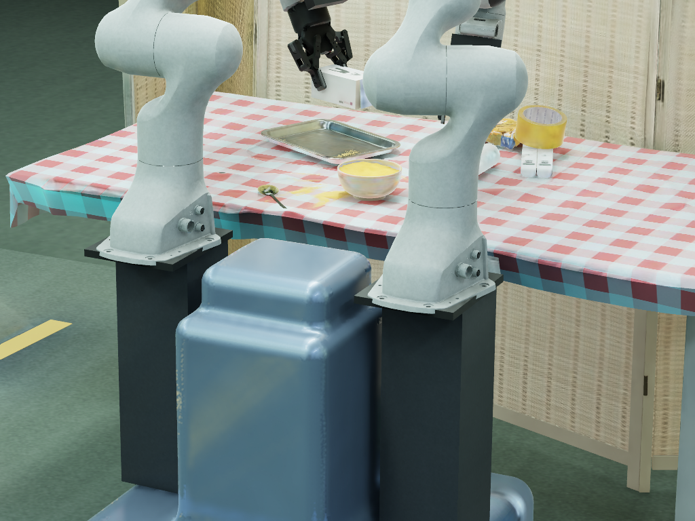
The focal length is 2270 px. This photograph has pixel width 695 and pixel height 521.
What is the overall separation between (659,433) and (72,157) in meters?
1.332

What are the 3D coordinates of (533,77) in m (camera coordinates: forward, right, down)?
(4.647, 0.382, -0.375)

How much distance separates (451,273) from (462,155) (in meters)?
0.185

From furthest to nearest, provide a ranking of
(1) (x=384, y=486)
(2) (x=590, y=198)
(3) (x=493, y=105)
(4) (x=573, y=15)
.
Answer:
(4) (x=573, y=15) → (2) (x=590, y=198) → (1) (x=384, y=486) → (3) (x=493, y=105)

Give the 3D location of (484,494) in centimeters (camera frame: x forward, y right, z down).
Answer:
(378.9, 23.0, 39.1)

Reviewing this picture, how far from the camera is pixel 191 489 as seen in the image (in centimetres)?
370.2

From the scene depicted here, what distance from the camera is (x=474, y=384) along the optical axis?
3667 millimetres

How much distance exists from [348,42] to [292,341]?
100.6cm

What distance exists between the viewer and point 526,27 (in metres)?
4.637

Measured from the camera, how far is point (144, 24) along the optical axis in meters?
3.718

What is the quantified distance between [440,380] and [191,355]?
1.310 feet

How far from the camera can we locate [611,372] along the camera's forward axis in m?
4.681

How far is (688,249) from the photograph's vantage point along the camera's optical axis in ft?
12.564

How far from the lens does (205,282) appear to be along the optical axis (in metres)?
3.639

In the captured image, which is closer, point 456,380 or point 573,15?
point 456,380

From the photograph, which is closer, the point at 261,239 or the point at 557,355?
the point at 261,239

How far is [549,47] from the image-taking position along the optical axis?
181.10 inches
